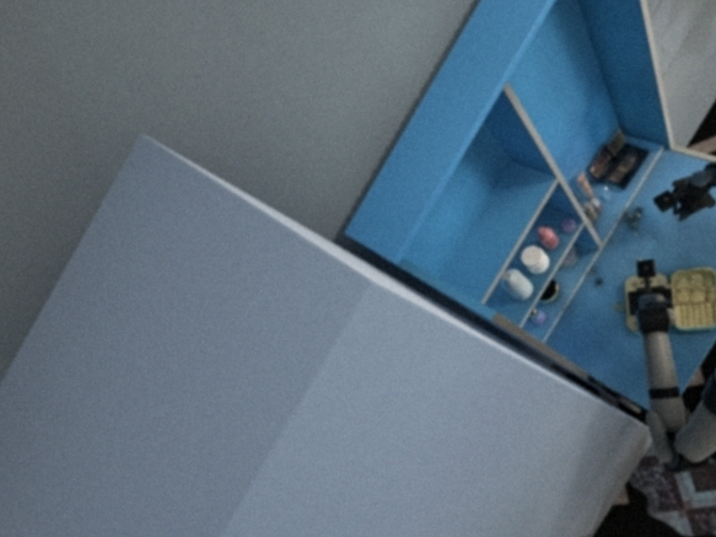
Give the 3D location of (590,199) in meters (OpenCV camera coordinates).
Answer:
(0.720, -0.206, 1.570)

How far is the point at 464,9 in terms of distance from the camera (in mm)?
1036

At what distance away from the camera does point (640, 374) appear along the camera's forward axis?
1336 mm

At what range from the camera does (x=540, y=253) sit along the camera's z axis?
132.7cm

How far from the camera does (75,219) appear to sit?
2.466 ft

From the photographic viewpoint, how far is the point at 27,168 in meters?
0.696

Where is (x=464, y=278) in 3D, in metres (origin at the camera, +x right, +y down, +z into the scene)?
(0.260, 0.028, 1.228)

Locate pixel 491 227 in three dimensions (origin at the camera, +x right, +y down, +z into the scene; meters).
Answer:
(0.323, -0.091, 1.229)

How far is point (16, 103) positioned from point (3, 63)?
4.3cm

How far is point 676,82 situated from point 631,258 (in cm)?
77.4

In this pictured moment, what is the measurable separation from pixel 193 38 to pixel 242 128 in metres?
0.137

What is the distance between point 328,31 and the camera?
87.5 centimetres

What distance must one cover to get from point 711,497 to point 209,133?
6.380ft

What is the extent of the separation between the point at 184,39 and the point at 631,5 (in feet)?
2.909

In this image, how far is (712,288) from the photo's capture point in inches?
50.98

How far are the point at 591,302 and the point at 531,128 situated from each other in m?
0.683

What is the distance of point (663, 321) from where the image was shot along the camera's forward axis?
1077 millimetres

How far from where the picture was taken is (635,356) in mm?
1358
